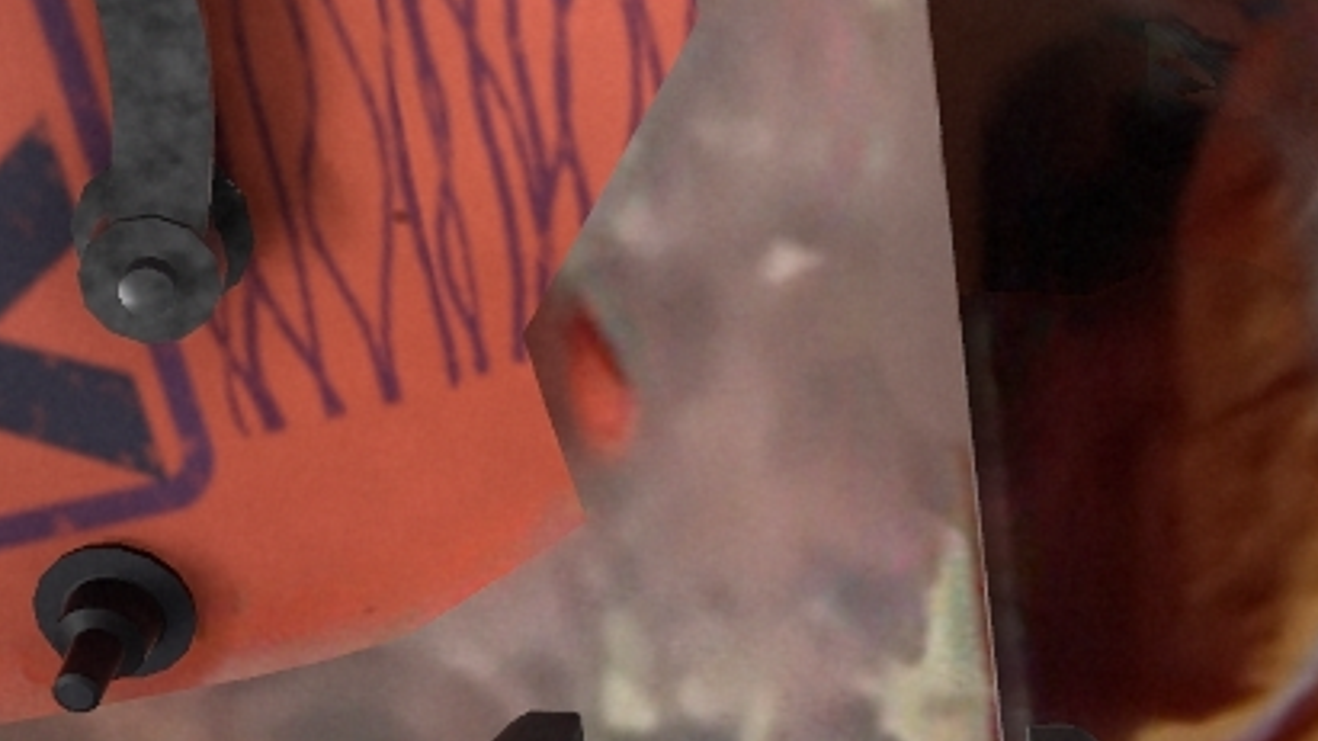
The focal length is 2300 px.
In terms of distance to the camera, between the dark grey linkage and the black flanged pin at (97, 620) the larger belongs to the black flanged pin.
